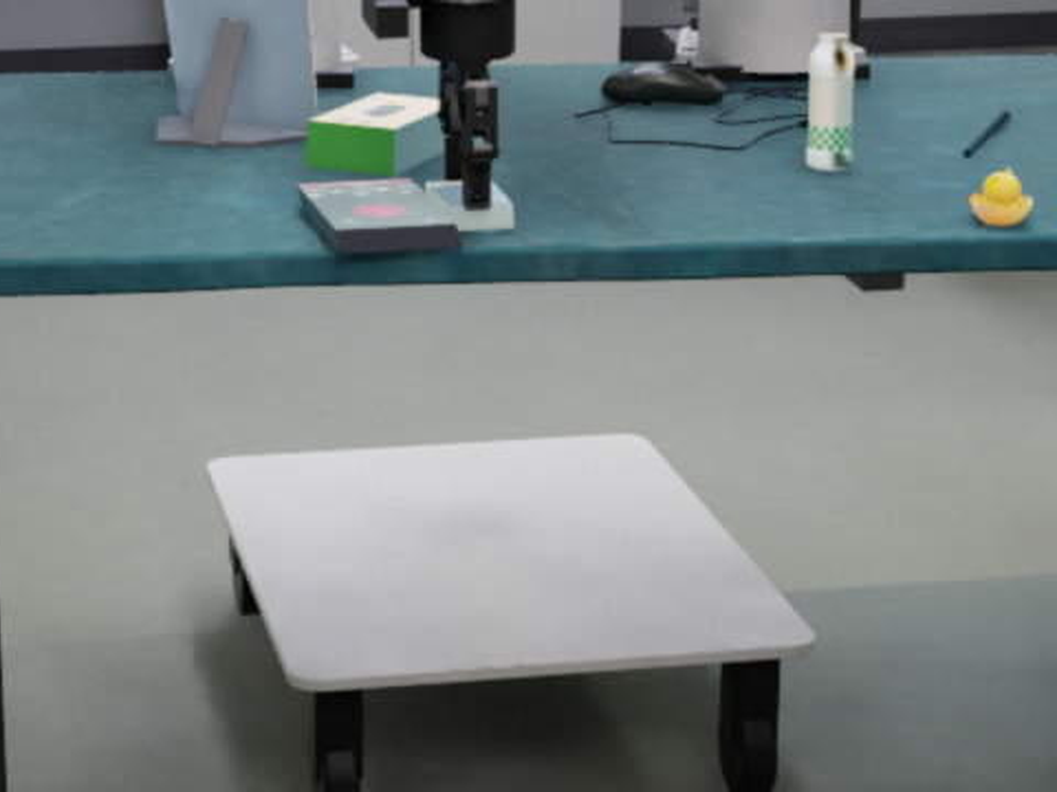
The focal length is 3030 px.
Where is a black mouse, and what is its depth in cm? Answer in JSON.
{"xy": [648, 89], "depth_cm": 280.8}
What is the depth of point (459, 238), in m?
2.32
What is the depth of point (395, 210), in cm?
236.6
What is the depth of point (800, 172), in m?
2.56
